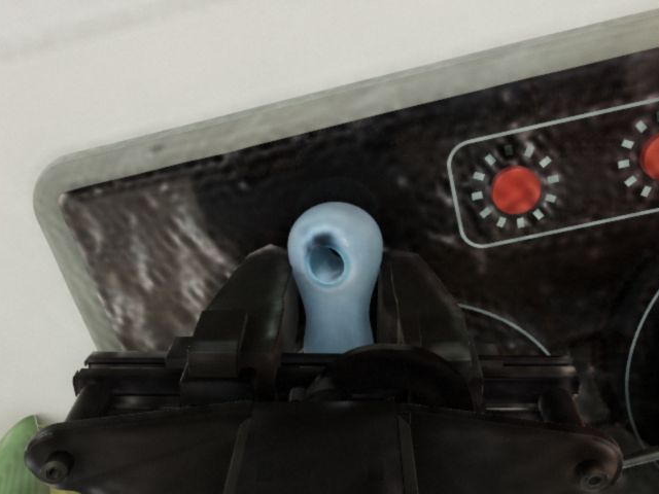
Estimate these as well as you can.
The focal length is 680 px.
### Give an estimate of the distance between the scoop at 333,304 and the spot at 442,202. In cm, please. Digits only.
4

### Which one is closer to the lens, the spot at 104,236 or the spot at 523,400, in this image?
spot at 523,400

### i need the depth for the scoop at 333,304
In cm, please. Digits only.
16

### What's the depth to the spot at 404,425? In cm, please. Digits only.
11

### What's the camera depth reading for the spot at 648,199? In cm, please. Digits only.
17

### The spot at 549,155 — depth? In cm, please. Digits only.
16

### So how far away from us is the spot at 479,31 in this picture? In cm, please. Digits only.
16

